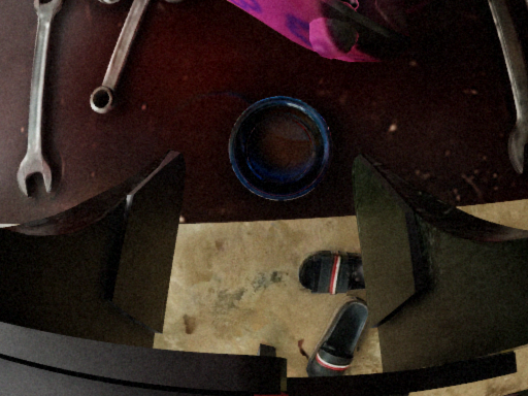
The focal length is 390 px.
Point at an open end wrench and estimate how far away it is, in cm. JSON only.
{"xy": [34, 150], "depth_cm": 17.3}
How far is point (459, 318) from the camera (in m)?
0.062
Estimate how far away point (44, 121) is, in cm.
17.6
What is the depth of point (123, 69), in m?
0.174
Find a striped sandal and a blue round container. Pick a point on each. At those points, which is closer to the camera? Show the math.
Striped sandal: at (324, 265), depth ≈ 87.2 cm
Blue round container: at (282, 155), depth ≈ 16.9 cm
Comparison: 16.9 < 87.2
Closer: blue round container
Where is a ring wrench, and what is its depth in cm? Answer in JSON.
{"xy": [132, 29], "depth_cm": 17.3}
